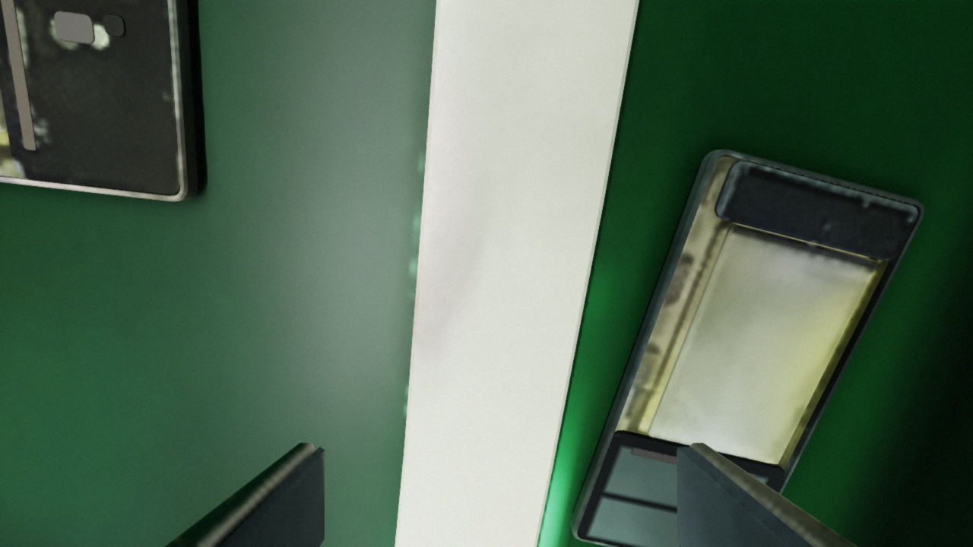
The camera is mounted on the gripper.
To point right at point [108, 166], I need to shift 12.2 cm left and 8.4 cm up.
Along the gripper's pointing direction, point [108, 166] lies ahead of the fingertips by 3.5 cm.
Projected onto the approach axis, the distance from the fingertips to point [576, 308] comes to 4.6 cm.
Aiming the tool tip at point [576, 308] without moving forward requires 2.7 cm right and 3.9 cm up.
